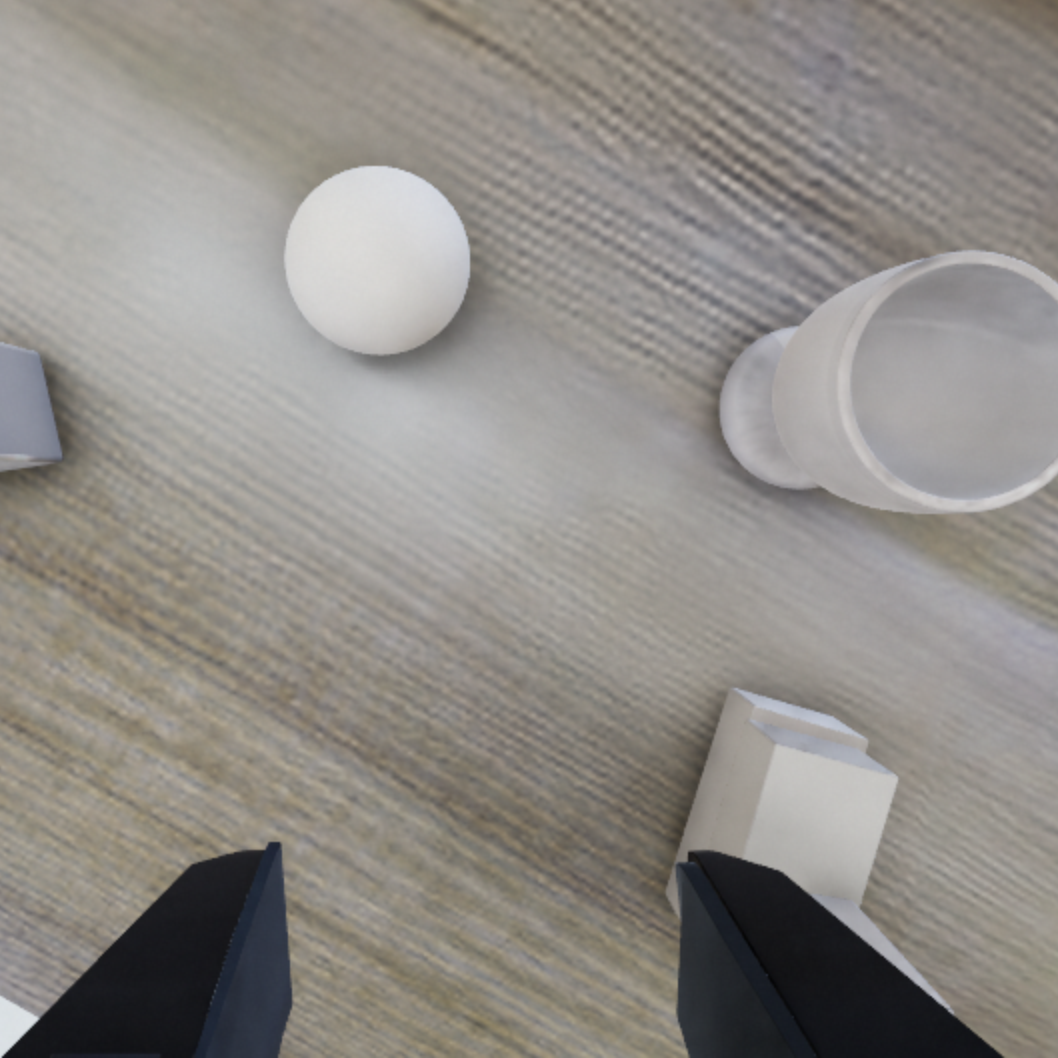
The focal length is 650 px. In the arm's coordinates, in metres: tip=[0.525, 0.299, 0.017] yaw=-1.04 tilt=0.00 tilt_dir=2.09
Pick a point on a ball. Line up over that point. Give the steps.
Ball: pixel (379, 251)
Spot straight below the gripper: (467, 704)
Error right in the picture: about -0.020 m
Error up in the picture: about 0.109 m
Picture right, in the arm's axes = (cos(yaw), sin(yaw)) = (cos(-1.04), sin(-1.04)) = (0.506, -0.862)
Picture up, in the arm's axes = (-sin(yaw), cos(yaw)) = (0.862, 0.506)
Move = error right * picture right + error up * picture up = -0.020 * (0.506, -0.862) + 0.109 * (0.862, 0.506) = (0.084, 0.072) m
Goal = tip + move = (0.525, 0.299) + (0.084, 0.072) = (0.609, 0.371) m
Distance to move = sqrt(0.084^2 + 0.072^2) = 0.111 m
Lined up to begin with (within 0.02 m)? 0.111 >= 0.02, so no
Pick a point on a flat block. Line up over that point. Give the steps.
Flat block: pixel (765, 821)
Spot straight below the gripper: (467, 704)
Error right in the picture: about 0.067 m
Error up in the picture: about -0.015 m
Picture right, in the arm's axes = (cos(yaw), sin(yaw)) = (cos(-1.04), sin(-1.04)) = (0.506, -0.862)
Picture up, in the arm's axes = (-sin(yaw), cos(yaw)) = (0.862, 0.506)
Move = error right * picture right + error up * picture up = 0.067 * (0.506, -0.862) + (-0.015) * (0.862, 0.506) = (0.021, -0.065) m
Goal = tip + move = (0.525, 0.299) + (0.021, -0.065) = (0.546, 0.234) m
Distance to move = sqrt(0.021^2 + (-0.065)^2) = 0.068 m
Lined up to begin with (within 0.02 m)? 0.068 >= 0.02, so no
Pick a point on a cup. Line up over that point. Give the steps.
Cup: pixel (1001, 339)
Spot straight below the gripper: (467, 704)
Error right in the picture: about 0.105 m
Error up in the picture: about 0.092 m
Picture right, in the arm's axes = (cos(yaw), sin(yaw)) = (cos(-1.04), sin(-1.04)) = (0.506, -0.862)
Picture up, in the arm's axes = (-sin(yaw), cos(yaw)) = (0.862, 0.506)
Move = error right * picture right + error up * picture up = 0.105 * (0.506, -0.862) + 0.092 * (0.862, 0.506) = (0.132, -0.044) m
Goal = tip + move = (0.525, 0.299) + (0.132, -0.044) = (0.657, 0.255) m
Distance to move = sqrt(0.132^2 + (-0.044)^2) = 0.139 m
Lined up to begin with (within 0.02 m)? 0.139 >= 0.02, so no
